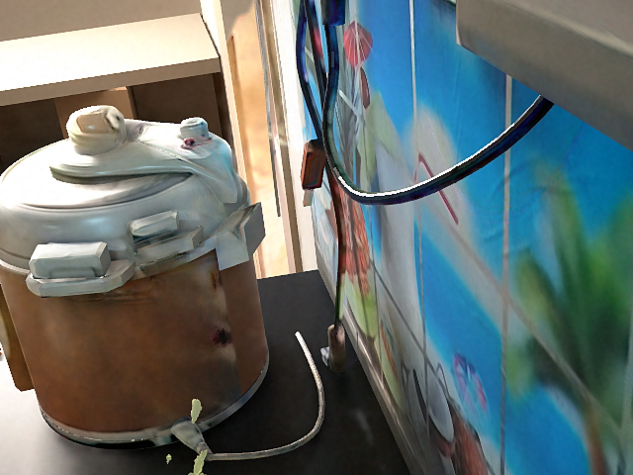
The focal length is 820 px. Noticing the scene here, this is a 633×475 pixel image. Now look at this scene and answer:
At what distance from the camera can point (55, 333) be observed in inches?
31.10

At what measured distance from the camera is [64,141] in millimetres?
907

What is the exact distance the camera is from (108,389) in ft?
2.66

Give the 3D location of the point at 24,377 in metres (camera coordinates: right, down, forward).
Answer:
(-0.315, 0.151, 0.883)

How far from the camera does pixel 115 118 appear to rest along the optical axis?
0.81 m

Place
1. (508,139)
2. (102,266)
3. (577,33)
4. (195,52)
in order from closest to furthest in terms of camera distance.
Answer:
1. (577,33)
2. (508,139)
3. (102,266)
4. (195,52)

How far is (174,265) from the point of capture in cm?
76.3

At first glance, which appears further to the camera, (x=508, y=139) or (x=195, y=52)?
(x=195, y=52)

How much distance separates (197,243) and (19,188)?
0.613 feet

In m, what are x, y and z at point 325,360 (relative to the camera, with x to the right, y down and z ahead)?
(0.011, 0.143, 0.951)

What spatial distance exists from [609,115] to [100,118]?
658mm

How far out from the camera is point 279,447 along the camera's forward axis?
31.80 inches

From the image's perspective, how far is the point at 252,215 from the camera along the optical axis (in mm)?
814

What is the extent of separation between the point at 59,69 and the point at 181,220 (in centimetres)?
168.2

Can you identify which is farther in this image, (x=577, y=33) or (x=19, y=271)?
(x=19, y=271)

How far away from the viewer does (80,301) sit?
2.502 ft

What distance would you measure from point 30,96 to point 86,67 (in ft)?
0.60
